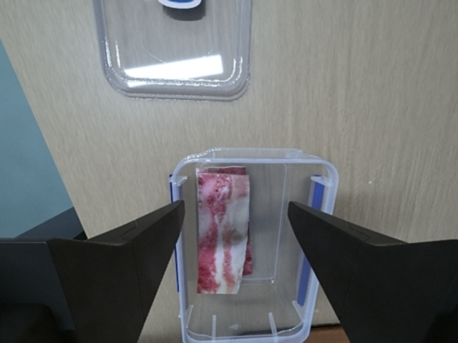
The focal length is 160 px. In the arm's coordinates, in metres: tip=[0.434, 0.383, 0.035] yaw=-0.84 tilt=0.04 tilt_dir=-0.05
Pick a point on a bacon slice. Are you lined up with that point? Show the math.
Bacon slice: at (215, 198)
Where the gripper would land: (230, 177)
Error right in the image: about -0.016 m
Error up in the image: about -0.022 m
Image right, in the arm's axes = (cos(yaw), sin(yaw)) = (cos(-0.84), sin(-0.84)) = (0.667, -0.745)
Image up, in the arm's axes = (-sin(yaw), cos(yaw)) = (0.745, 0.667)
Move = error right * image right + error up * image up = -0.016 * (0.667, -0.745) + (-0.022) * (0.745, 0.667) = (-0.027, -0.003) m
Goal = tip + move = (0.434, 0.383) + (-0.027, -0.003) = (0.407, 0.380) m
Distance to move = sqrt((-0.027)^2 + (-0.003)^2) = 0.027 m
Lined up (within 0.02 m)? 0.027 >= 0.02, so no
